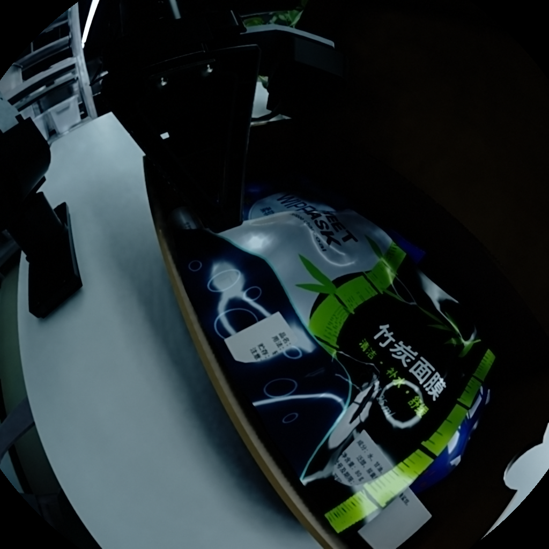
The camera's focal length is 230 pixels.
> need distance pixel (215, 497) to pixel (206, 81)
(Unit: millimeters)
About 221 mm.
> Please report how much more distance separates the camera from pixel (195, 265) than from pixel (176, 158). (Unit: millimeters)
Approximately 35 mm.
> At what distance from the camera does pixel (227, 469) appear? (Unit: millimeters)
104 mm.
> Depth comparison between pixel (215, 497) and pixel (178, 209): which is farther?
I'd go with pixel (178, 209).
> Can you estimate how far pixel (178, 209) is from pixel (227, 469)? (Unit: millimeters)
Looks like 208 mm.
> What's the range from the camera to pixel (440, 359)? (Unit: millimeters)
The depth is 83 mm.
